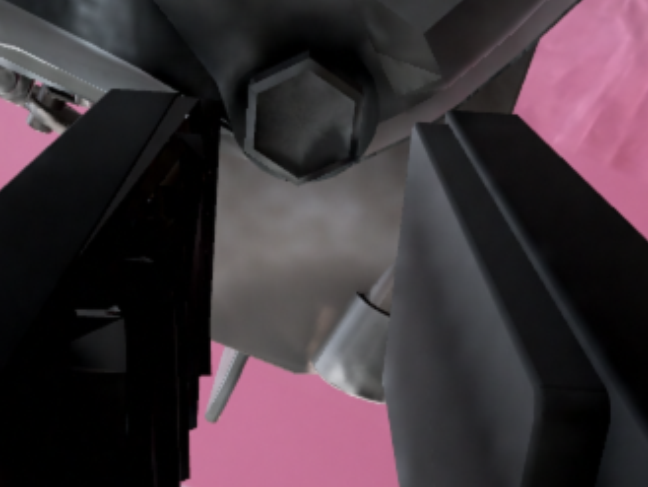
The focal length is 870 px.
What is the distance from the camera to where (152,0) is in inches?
3.21

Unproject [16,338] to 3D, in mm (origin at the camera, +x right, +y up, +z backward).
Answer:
(-13, -4, -35)

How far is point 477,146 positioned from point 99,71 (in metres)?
0.039

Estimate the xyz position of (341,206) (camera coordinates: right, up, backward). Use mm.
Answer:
(2, 5, -122)

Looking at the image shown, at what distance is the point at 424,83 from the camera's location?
0.087m

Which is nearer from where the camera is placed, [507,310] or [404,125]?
[507,310]

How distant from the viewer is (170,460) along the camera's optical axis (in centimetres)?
6.0

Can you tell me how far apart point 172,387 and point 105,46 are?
3.6 centimetres

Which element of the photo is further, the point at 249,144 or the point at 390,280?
the point at 390,280

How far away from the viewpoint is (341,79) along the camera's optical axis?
83mm

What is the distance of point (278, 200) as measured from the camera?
0.122 metres

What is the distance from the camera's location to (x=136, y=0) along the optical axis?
8.0 centimetres

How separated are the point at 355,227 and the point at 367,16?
1.79 inches

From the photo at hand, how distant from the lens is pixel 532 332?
0.136ft

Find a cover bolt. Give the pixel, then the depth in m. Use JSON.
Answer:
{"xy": [272, 129], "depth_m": 0.084}

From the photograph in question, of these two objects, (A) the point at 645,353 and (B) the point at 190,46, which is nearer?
(A) the point at 645,353

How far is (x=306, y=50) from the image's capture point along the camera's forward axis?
8.6cm
